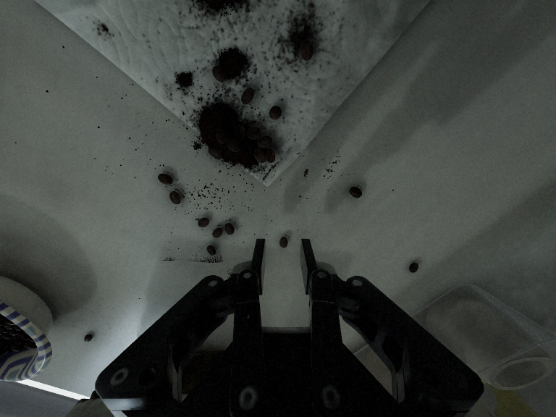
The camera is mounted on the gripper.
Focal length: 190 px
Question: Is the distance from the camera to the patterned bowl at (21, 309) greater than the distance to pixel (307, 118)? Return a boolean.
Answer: true

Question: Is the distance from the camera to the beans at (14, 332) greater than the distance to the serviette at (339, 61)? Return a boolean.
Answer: true

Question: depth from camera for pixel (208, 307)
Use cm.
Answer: Roughly 11.2 cm.

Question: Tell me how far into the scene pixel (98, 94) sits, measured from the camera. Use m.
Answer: It's 0.131 m away.

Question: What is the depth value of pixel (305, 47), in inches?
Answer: About 4.5 in.

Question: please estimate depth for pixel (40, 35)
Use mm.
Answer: It's roughly 119 mm from the lens.

